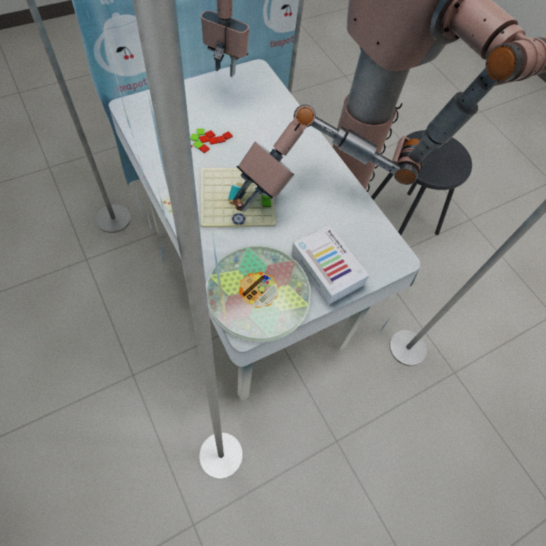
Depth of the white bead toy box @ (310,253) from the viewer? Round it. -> About 4 feet
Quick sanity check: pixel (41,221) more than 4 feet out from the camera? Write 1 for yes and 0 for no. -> 1
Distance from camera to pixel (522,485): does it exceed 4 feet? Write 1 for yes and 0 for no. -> 1
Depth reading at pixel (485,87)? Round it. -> About 3 feet
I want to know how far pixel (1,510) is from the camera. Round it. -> About 5 feet
